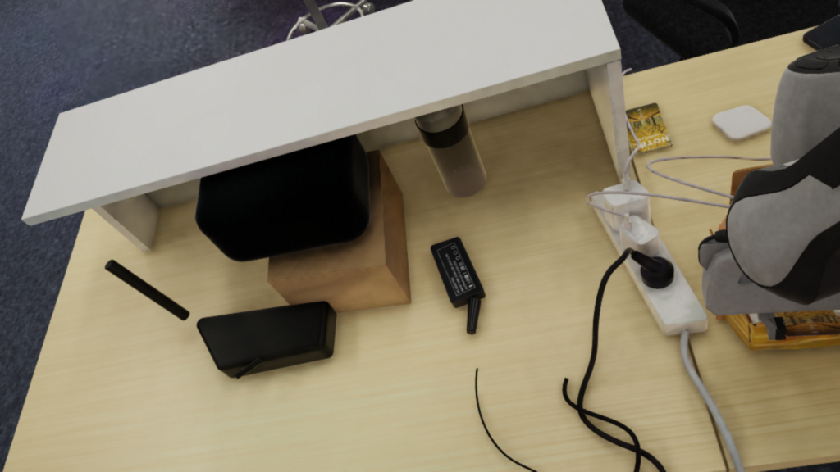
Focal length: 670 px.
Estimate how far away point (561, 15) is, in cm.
80.5
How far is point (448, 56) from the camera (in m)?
0.826
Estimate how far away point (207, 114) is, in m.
0.912
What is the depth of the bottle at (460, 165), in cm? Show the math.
Real size ≈ 6.2 cm
Endpoints: (439, 174), (479, 158)
Size in the image = √((479 − 439)² + (174 − 158)²) = 43 px
Depth = focal length × real size / size in the image = 670 × 6.2 / 43 = 96.6 cm
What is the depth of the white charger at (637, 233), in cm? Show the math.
Real size ≈ 4.8 cm
Endpoints: (619, 228), (659, 241)
Size in the image = √((659 − 619)² + (241 − 228)²) = 42 px
Depth = focal length × real size / size in the image = 670 × 4.8 / 42 = 76.6 cm
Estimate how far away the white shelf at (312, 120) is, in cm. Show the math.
Real size ≈ 80.2 cm
Endpoints: (42, 160), (622, 76)
Size in the image = √((622 − 42)² + (160 − 76)²) = 586 px
Depth = focal length × real size / size in the image = 670 × 80.2 / 586 = 91.7 cm
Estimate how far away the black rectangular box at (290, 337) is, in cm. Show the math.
Real size ≈ 18.4 cm
Endpoints: (207, 349), (336, 331)
Size in the image = √((336 − 207)² + (349 − 331)²) = 130 px
Depth = focal length × real size / size in the image = 670 × 18.4 / 130 = 94.8 cm
